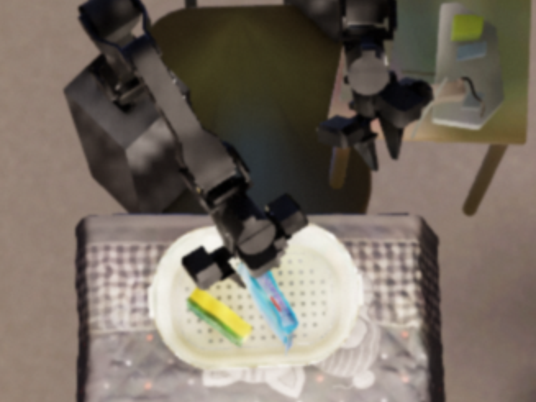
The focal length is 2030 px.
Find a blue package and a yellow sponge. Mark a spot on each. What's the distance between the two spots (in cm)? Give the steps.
Blue package: at (259, 287), depth: about 301.1 cm
Yellow sponge: at (225, 325), depth: about 300.6 cm
Difference in the image plane: about 7.6 cm
Depth difference = 301.1 - 300.6 = 0.5 cm
Total distance = sqrt(difference in the image plane^2 + depth difference^2) = sqrt(7.6^2 + 0.5^2) = 7.6 cm
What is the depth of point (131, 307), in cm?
309.3
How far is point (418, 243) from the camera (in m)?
3.109
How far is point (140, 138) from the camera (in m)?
3.166
